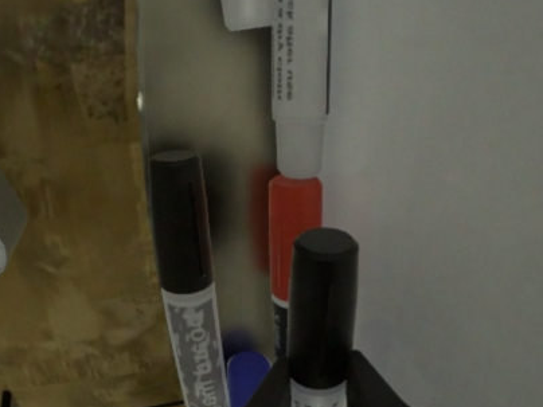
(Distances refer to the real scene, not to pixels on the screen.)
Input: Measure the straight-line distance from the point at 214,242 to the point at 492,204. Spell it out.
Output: Ninety-six millimetres
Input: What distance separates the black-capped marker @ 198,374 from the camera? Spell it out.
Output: One hundred thirty-seven millimetres
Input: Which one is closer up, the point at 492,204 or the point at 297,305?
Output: The point at 492,204
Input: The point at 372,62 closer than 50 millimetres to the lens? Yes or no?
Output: No
